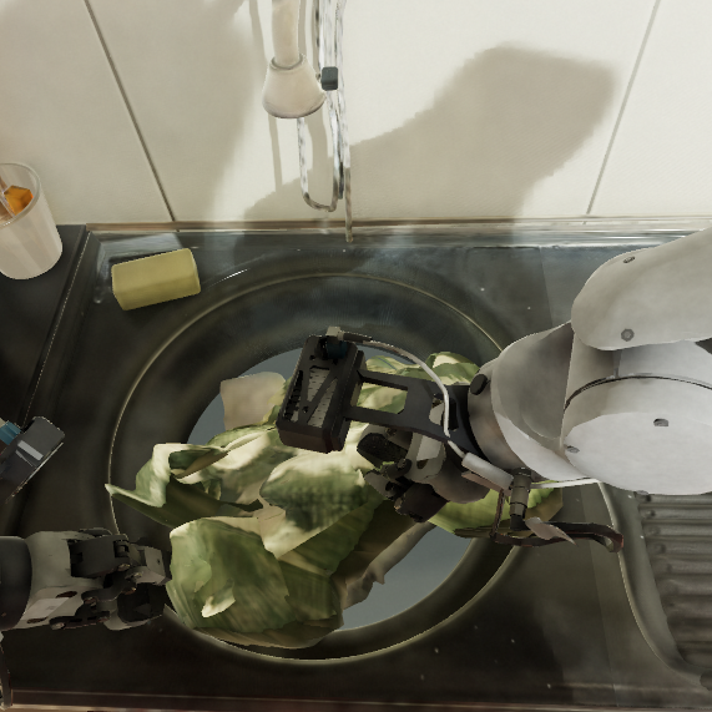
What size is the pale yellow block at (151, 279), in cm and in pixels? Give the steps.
Actual size ~ 9.2 cm
Edges: (113, 289), (196, 269)
Size in the image = sqrt((196 - 113)**2 + (289 - 269)**2) = 85 px
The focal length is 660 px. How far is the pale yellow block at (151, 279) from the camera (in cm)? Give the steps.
Distance = focal length * actual size / size in the image = 660 * 9.2 / 85 = 71.4 cm
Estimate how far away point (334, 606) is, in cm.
52.1
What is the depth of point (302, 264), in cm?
78.5
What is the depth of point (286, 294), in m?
0.823
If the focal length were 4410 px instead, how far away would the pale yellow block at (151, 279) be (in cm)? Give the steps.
Distance = focal length * actual size / size in the image = 4410 * 9.2 / 85 = 477.3 cm
